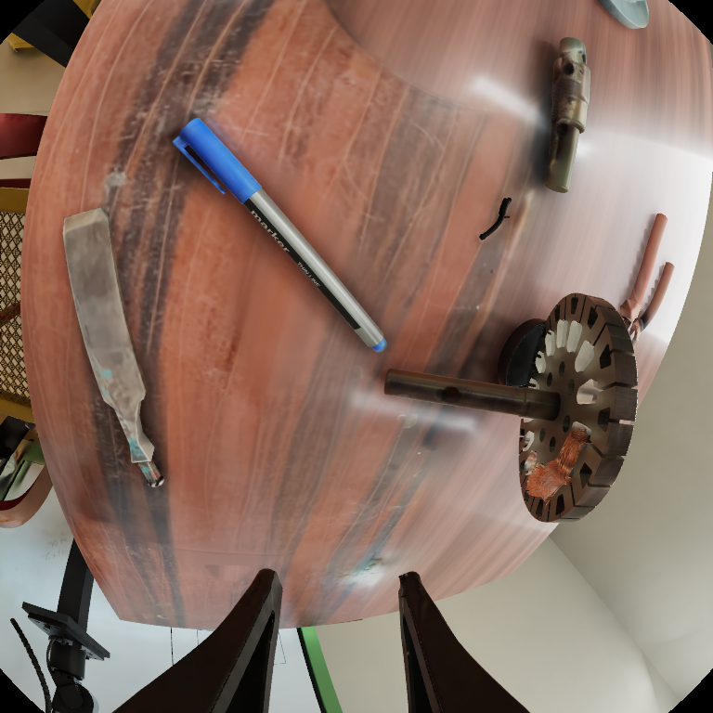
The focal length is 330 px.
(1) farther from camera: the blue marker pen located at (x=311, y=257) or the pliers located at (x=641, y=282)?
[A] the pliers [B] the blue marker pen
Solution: A
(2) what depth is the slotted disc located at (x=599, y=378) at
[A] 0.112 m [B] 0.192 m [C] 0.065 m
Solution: A
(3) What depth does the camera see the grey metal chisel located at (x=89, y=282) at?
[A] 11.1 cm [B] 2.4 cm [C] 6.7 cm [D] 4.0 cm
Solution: A
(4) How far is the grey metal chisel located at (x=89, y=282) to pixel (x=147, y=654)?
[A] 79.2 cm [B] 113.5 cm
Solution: A
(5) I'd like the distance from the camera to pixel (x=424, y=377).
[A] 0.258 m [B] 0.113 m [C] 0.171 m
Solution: C
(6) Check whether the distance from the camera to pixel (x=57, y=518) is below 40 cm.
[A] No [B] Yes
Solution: A
